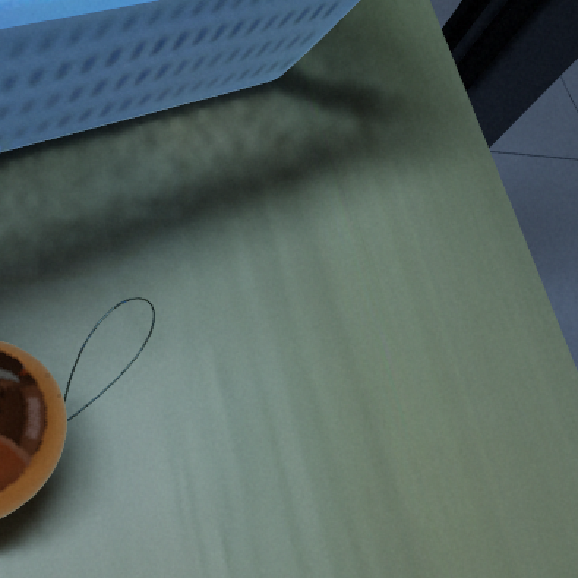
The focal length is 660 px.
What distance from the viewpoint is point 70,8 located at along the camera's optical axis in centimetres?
14.1

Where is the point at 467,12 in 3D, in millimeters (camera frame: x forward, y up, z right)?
(720, 314, 203)

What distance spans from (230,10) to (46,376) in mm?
127

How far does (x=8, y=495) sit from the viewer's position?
158 mm

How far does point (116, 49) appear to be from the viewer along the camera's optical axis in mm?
198

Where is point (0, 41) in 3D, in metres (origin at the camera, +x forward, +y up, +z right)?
(0.166, 0.063, -0.072)

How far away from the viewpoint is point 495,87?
729mm

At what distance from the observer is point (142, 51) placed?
0.208 metres

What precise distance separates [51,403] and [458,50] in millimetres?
688

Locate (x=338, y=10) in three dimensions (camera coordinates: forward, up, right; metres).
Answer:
(0.254, 0.110, 0.020)

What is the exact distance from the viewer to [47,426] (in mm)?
164

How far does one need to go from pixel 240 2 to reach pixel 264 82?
0.272 feet

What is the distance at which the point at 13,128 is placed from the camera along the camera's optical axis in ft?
0.705

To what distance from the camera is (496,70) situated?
703 millimetres

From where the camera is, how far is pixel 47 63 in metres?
0.187
